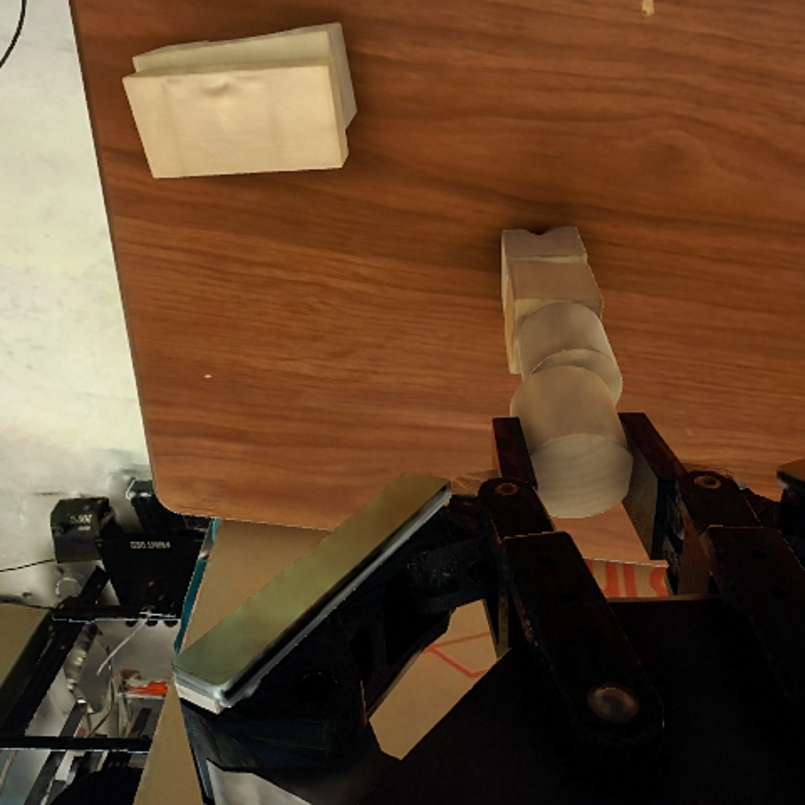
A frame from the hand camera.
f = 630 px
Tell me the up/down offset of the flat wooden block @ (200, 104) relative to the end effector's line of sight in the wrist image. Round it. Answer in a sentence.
Aligning the fingers with the flat wooden block @ (200, 104), as seen in the wrist camera, takes a vertical move of 9 cm up.

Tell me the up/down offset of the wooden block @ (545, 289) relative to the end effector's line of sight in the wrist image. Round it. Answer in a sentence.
Aligning the fingers with the wooden block @ (545, 289), as seen in the wrist camera, takes a vertical move of 3 cm up.

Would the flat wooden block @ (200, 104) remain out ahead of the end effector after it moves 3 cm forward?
Yep.

